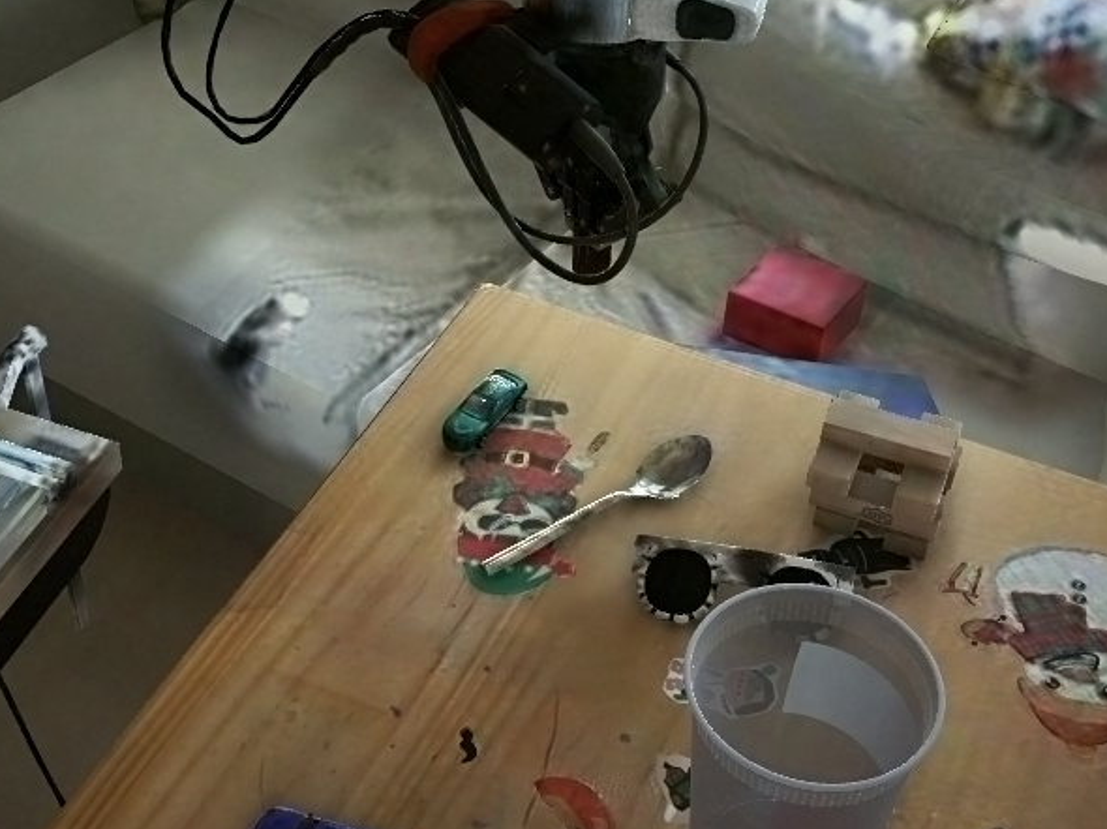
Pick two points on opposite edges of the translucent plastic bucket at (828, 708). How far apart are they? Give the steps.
Real size ≈ 10.8 cm
Edge pixels: (692, 730), (939, 730)
Size in the image = 939 - 692 = 247 px
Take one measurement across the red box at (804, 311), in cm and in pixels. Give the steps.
Real size ≈ 15.1 cm
Edge pixels: (735, 285), (852, 330)
Size in the image = √((852 - 735)² + (330 - 285)²) = 125 px
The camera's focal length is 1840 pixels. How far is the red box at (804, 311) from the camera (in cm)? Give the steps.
Depth = focal length · real size / size in the image = 1840 · 15.1 / 125 = 222.3 cm
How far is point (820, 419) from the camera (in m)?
1.163
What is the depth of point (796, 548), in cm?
107.7
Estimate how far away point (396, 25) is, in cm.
98.4
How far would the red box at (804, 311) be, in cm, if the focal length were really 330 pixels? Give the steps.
Depth = focal length · real size / size in the image = 330 · 15.1 / 125 = 39.9 cm
